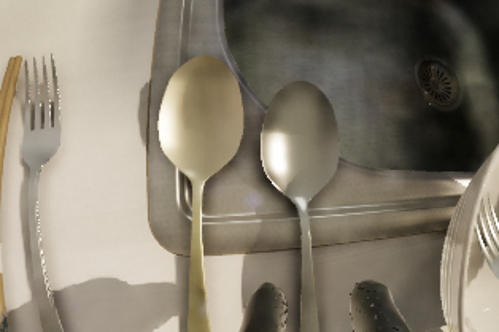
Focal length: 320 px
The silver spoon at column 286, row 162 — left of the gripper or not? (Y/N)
Y
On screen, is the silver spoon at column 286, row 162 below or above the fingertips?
above
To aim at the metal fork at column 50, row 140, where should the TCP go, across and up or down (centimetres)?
left 14.2, up 4.2
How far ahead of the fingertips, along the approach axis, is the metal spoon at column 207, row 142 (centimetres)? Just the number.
7.3
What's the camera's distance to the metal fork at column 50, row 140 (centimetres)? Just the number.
14.1
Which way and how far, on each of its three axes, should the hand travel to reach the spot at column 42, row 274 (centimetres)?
left 13.7, down 1.3, forward 0.8
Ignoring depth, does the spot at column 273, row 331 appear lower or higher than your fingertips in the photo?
lower
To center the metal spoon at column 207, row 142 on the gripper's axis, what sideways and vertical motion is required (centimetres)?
left 5.4, up 3.0
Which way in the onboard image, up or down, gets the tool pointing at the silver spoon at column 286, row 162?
up
